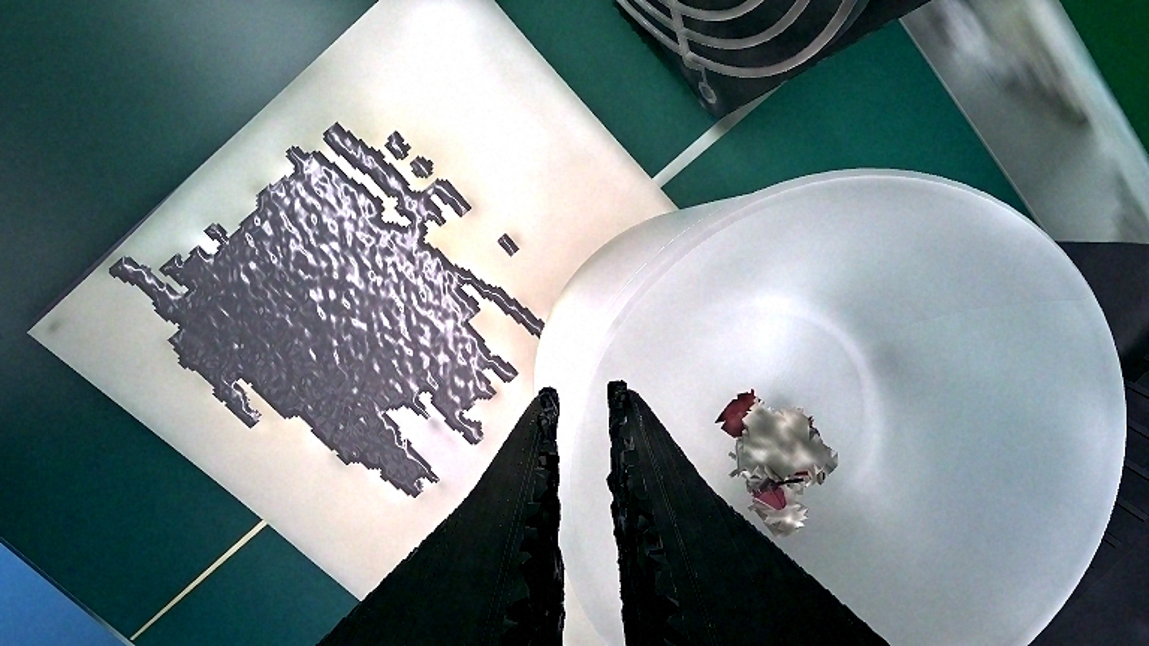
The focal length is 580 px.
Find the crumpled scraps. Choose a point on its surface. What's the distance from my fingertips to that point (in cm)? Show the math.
Where the fingertips would meet: pixel (587, 415), depth ≈ 10.0 cm
Crumpled scraps: pixel (777, 443), depth ≈ 10.4 cm
Ahead = object depth - fingertip depth = 10.4 - 10.0 = 0.4 cm
Right of the fingertips ≈ 3.4 cm
Down from the fingertips ≈ 0.6 cm
Distance = √(ahead² + right² + down²) = √(0.4² + 3.4² + 0.6²) = 3.5 cm
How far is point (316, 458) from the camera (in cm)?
17.4
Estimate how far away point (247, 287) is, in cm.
16.3
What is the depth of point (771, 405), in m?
0.113
